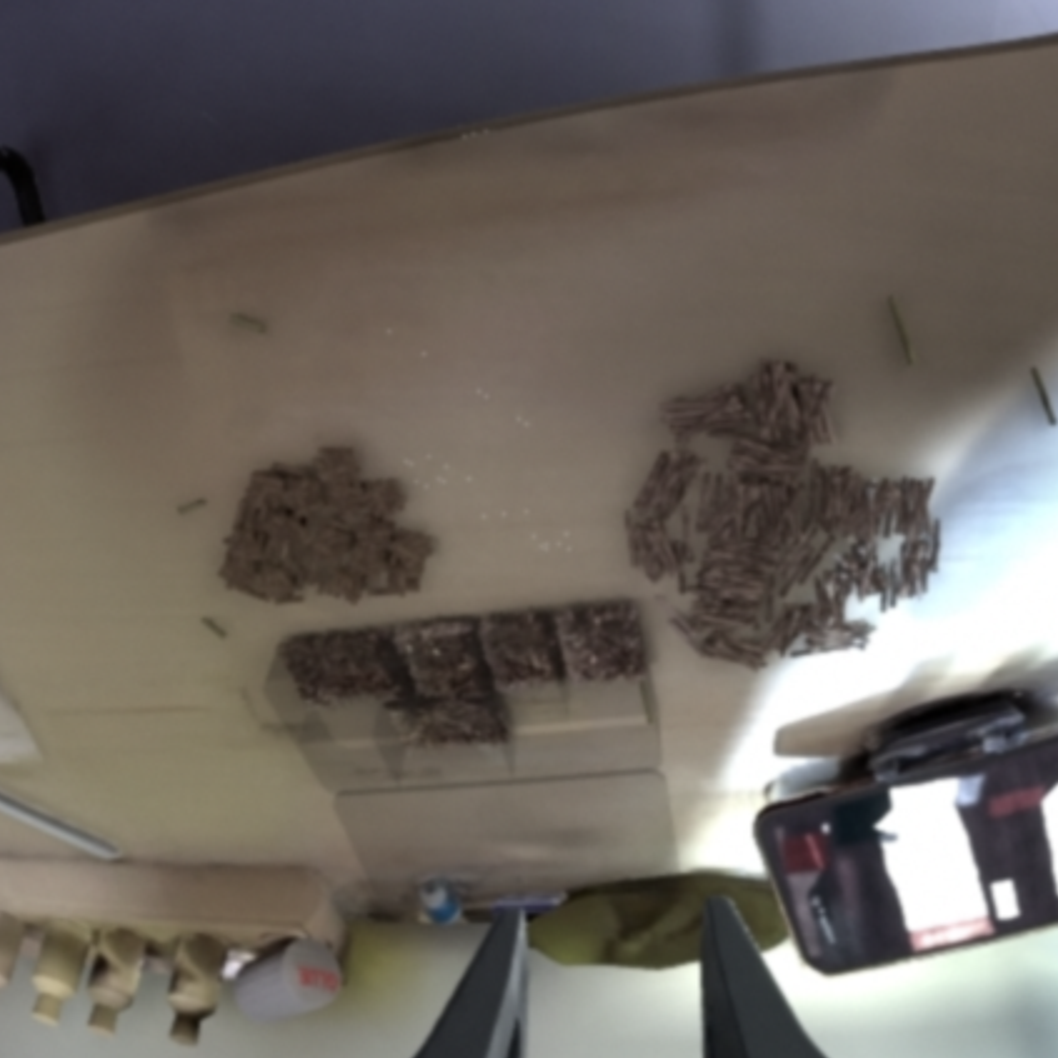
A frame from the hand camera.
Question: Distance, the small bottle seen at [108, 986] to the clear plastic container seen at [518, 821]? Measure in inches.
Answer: It comes to 9.2 inches.

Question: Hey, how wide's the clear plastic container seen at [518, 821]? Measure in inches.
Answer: Roughly 4.8 inches.

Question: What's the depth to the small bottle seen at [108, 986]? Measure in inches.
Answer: I'd say 15.1 inches.

